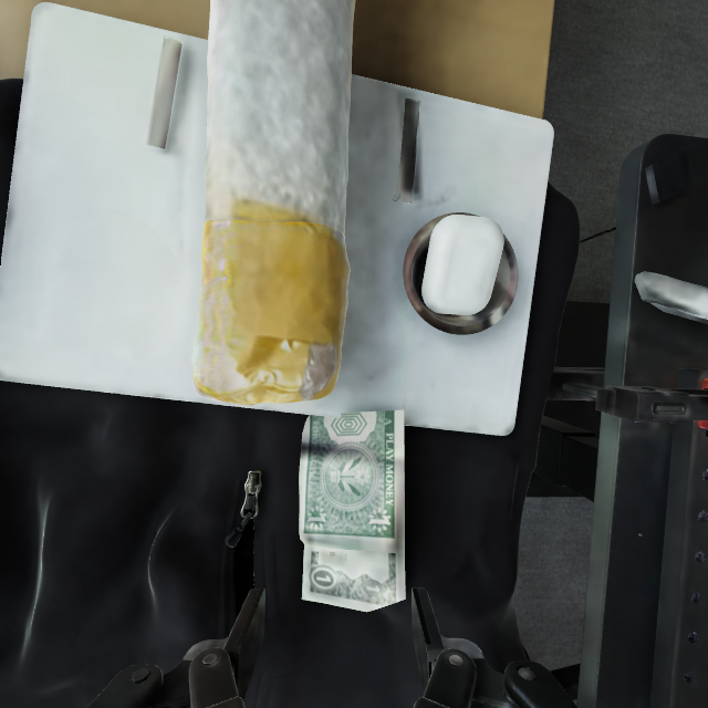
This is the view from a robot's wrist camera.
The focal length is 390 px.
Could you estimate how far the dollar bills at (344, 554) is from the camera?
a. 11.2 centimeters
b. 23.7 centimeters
b.
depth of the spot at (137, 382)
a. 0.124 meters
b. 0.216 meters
b.
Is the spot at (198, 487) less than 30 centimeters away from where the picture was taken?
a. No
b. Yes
b.
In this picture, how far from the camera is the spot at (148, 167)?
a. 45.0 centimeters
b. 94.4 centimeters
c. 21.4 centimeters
c.
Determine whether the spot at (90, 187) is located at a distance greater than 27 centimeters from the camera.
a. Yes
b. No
b.
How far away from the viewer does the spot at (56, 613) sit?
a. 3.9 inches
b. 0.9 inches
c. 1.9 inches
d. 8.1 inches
d.
